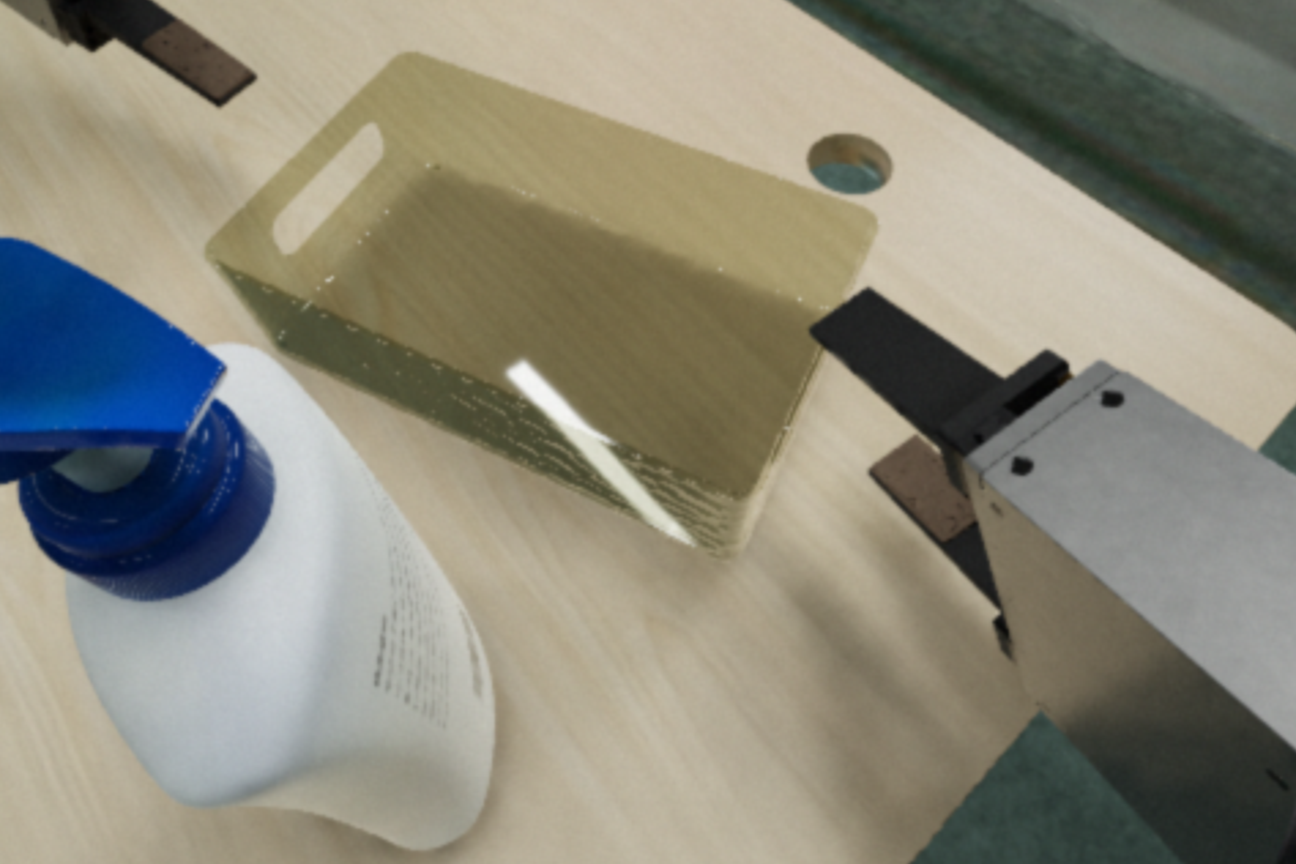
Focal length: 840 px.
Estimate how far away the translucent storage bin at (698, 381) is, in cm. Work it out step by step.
True size: about 27.3 cm
Edges: (289, 161), (813, 393)
Size in pixels = sqrt((813 - 289)^2 + (393 - 161)^2) = 573 px
Distance from the camera = focal length * true size / size in pixels = 840 * 27.3 / 573 = 40.0 cm
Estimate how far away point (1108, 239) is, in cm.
46.3
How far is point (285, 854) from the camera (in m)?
0.305
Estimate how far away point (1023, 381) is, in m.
0.212
